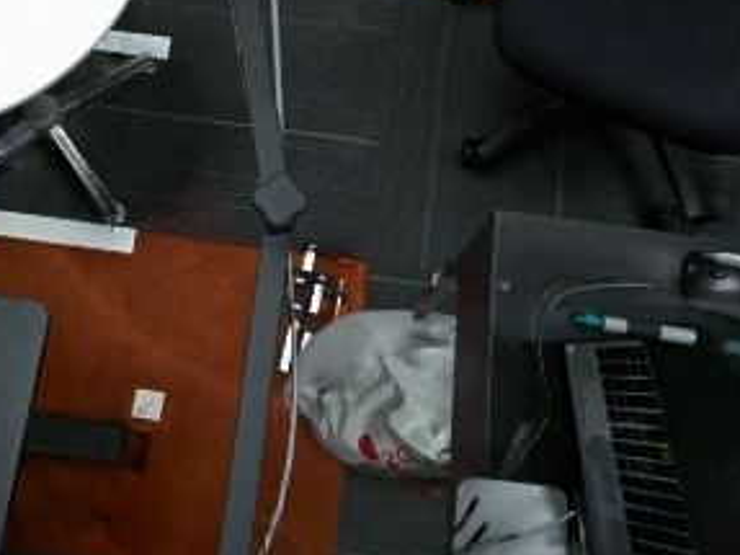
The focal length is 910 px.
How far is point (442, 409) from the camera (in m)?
1.48
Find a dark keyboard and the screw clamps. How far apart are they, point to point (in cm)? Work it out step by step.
Dark keyboard: at (622, 455), depth ≈ 88.6 cm
Screw clamps: at (313, 251), depth ≈ 173.8 cm
Difference across the image ≈ 28.6 cm
Depth difference = 173.8 - 88.6 = 85.2 cm
Distance = sqrt(difference across the image^2 + depth difference^2) = sqrt(28.6^2 + 85.2^2) = 89.9 cm
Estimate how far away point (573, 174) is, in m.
1.80
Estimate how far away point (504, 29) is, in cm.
142.0
